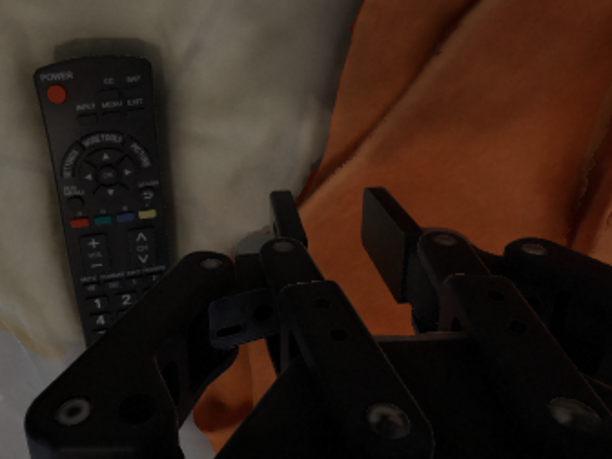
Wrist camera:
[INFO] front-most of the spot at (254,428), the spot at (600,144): spot at (254,428)
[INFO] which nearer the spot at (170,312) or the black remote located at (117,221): spot at (170,312)
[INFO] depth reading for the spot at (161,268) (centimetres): 25
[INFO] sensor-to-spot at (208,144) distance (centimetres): 22
